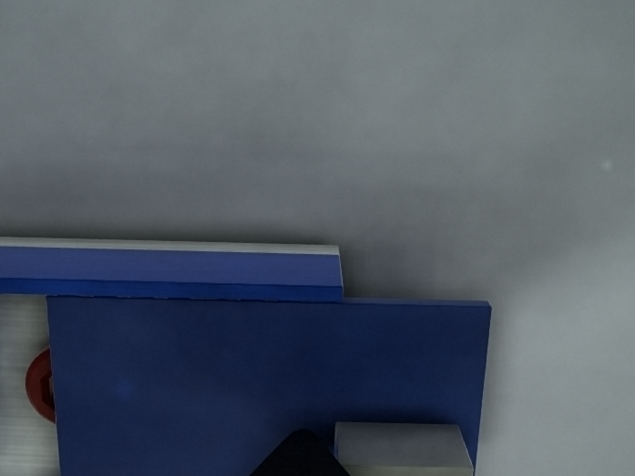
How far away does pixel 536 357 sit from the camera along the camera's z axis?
15.4 centimetres

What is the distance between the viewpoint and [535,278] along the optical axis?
0.490ft

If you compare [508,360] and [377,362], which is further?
[508,360]

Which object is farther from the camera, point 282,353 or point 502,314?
point 502,314

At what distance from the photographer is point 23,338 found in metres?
0.145

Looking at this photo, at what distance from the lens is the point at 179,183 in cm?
14.3

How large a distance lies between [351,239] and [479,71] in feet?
0.132

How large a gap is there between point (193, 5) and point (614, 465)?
13.0 centimetres

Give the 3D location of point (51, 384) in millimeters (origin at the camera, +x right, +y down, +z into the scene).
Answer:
(-52, 29, 144)

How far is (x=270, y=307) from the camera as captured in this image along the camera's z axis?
0.126m

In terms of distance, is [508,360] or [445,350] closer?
[445,350]

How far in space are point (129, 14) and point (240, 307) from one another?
57 mm

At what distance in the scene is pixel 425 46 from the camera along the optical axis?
5.36 inches

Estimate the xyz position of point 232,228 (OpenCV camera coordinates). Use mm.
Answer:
(-17, -2, 146)

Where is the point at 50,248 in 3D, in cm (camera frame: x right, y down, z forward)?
(-5.0, 0.2, 13.9)

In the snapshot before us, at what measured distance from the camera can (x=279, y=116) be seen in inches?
5.49

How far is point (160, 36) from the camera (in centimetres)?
13.5

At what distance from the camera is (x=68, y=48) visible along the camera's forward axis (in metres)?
0.136

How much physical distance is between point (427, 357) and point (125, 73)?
7.6cm

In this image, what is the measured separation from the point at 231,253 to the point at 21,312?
4.3cm

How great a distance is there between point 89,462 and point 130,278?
0.037 m
